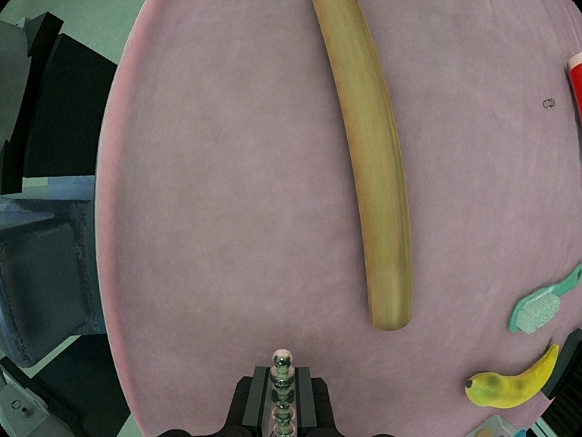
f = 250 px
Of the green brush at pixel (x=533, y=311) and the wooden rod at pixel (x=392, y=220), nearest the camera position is the wooden rod.
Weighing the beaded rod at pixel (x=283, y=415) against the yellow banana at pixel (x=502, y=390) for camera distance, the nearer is the beaded rod.
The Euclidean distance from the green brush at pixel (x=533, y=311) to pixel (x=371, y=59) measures 0.239 meters.
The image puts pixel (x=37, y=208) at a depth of 0.226 meters.
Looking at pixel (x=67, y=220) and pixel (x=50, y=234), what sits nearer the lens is pixel (x=50, y=234).
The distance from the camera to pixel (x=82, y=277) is 0.292 meters.
